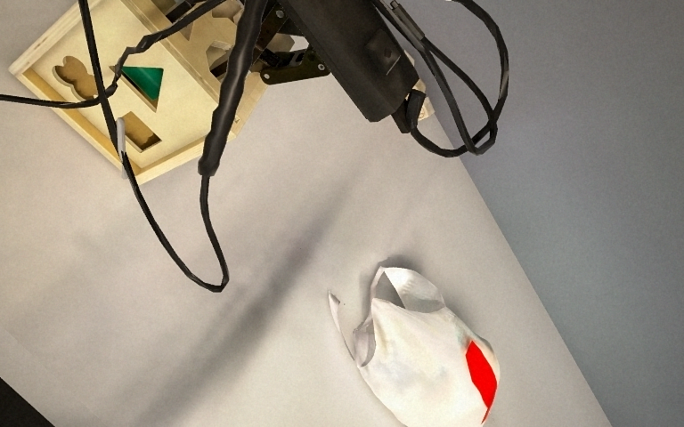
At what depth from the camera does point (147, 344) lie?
500 millimetres

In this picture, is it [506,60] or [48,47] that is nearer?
[506,60]

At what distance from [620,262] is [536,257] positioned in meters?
0.151

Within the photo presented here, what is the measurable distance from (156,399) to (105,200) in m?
0.178

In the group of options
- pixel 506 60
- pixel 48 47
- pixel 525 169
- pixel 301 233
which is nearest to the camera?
pixel 506 60

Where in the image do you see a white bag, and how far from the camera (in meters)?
[435, 345], 0.706 meters

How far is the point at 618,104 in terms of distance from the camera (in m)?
0.913

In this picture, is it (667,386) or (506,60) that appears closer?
(506,60)

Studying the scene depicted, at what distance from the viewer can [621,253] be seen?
3.526 feet

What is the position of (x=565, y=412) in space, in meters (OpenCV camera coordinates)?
(0.454, 0.405, 1.170)

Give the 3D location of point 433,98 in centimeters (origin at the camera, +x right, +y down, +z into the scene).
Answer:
(16.4, -20.7, 103.1)

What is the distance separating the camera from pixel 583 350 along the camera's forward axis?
1.256m

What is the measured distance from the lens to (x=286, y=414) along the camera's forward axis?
1.971ft

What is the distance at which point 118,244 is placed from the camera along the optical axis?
0.503 meters

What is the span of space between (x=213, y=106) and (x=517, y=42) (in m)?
0.633

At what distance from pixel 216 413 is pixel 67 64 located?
0.340 m

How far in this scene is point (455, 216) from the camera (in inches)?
39.81

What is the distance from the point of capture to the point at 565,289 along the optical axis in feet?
3.852
